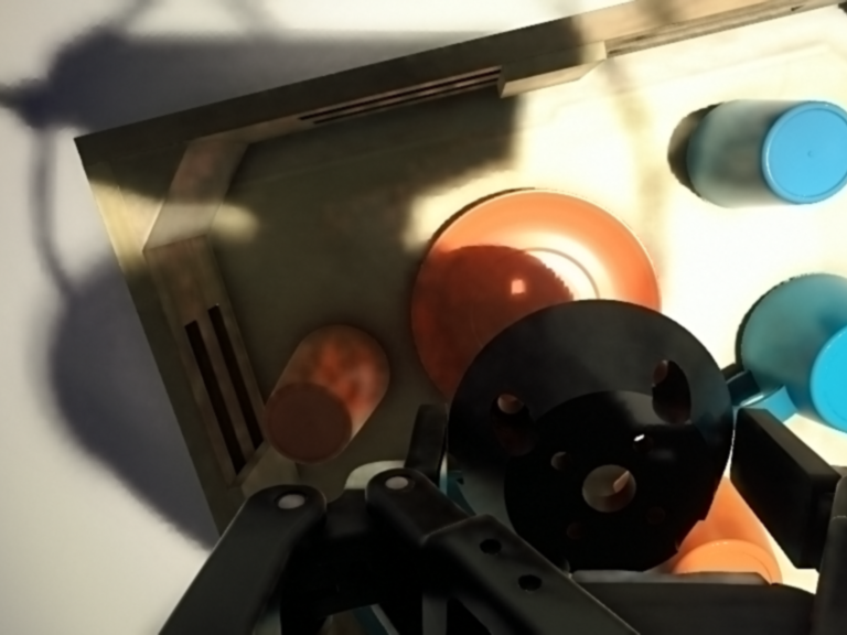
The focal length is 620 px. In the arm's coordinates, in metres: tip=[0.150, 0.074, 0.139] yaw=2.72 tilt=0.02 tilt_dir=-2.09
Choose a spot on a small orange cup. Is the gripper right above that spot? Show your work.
Small orange cup: at (330, 391)
Spot straight below the gripper: (549, 337)
Gap right in the picture ≈ -0.077 m
Gap up in the picture ≈ -0.006 m
Picture right, in the arm's axes = (cos(yaw), sin(yaw)) = (cos(2.72), sin(2.72)) = (-0.912, 0.409)
Picture up, in the arm's axes = (-sin(yaw), cos(yaw)) = (-0.409, -0.912)
Move = gap right · picture right + gap up · picture up = -0.077 · (-0.912, 0.409) + (-0.006) · (-0.409, -0.912) = (0.073, -0.026) m
Goal = tip + move = (0.150, 0.074) + (0.073, -0.026) = (0.223, 0.048) m
Length of the move = √(0.073² + (-0.026)²) = 0.077 m
Lined up (within 0.02 m)? 0.077 ≥ 0.02, so no
